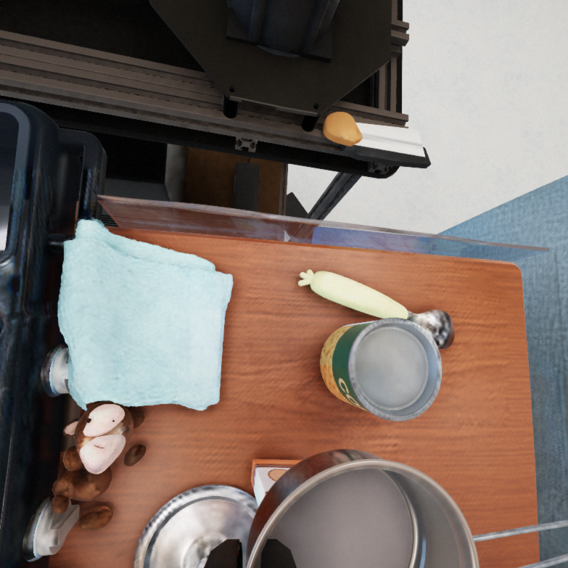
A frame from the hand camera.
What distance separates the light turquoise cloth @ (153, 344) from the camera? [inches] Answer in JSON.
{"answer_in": 8.0}
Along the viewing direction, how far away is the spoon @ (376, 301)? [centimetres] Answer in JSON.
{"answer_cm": 24.9}
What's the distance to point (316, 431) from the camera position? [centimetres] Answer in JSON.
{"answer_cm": 23.2}
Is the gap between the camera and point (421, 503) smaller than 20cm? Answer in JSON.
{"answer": true}
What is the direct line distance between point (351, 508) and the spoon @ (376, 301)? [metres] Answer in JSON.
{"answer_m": 0.150}
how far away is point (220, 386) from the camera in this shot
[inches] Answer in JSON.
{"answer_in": 8.8}
